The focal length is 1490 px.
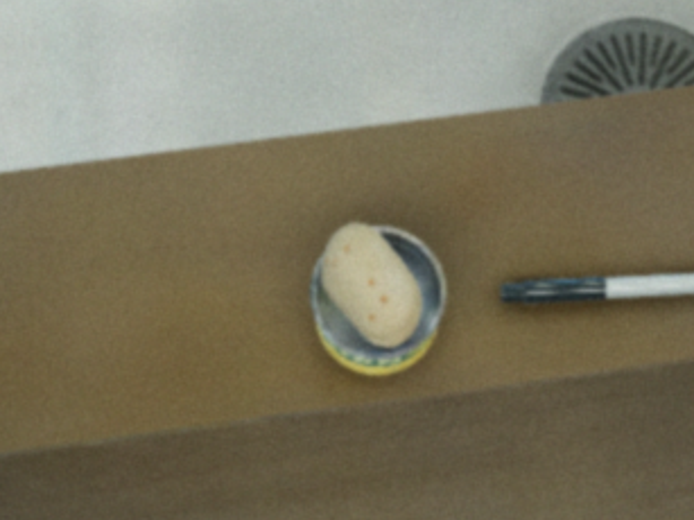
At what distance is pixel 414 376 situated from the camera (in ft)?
2.52

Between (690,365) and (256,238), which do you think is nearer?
(256,238)

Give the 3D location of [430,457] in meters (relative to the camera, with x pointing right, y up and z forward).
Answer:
(0.050, -0.118, 0.886)

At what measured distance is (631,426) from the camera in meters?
0.89

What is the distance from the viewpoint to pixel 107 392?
767 millimetres

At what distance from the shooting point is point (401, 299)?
689 millimetres

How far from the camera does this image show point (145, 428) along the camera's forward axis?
0.76 m

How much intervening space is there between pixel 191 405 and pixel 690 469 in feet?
1.03

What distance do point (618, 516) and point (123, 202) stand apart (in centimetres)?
34.5

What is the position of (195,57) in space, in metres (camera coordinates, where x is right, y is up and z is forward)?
(-0.171, 0.228, 1.688)

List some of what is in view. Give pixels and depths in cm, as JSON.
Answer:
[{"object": "beige potato", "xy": [358, 290], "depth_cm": 68.9}]

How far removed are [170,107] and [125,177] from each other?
894 mm

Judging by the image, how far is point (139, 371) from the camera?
2.524 feet

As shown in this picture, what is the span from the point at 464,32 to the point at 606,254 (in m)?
0.95

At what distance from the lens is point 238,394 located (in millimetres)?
766

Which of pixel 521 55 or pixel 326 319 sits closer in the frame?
pixel 326 319

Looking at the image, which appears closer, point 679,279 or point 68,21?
point 679,279

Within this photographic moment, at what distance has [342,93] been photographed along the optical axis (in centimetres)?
168.0
